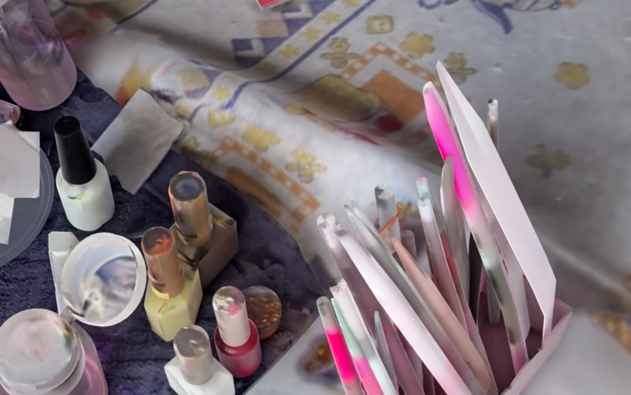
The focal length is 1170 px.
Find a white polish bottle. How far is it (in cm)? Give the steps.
Pixel: (87, 198)
Endpoints: (62, 203), (111, 189)
Apparent span = sqrt((111 - 62)**2 + (203 - 189)**2) = 51 px
True span ~ 2.7 cm
Depth = focal length * true span / apparent span = 1170 * 2.7 / 51 = 61.9 cm
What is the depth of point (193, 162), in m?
0.658
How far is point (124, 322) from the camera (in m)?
0.617
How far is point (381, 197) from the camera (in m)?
0.465
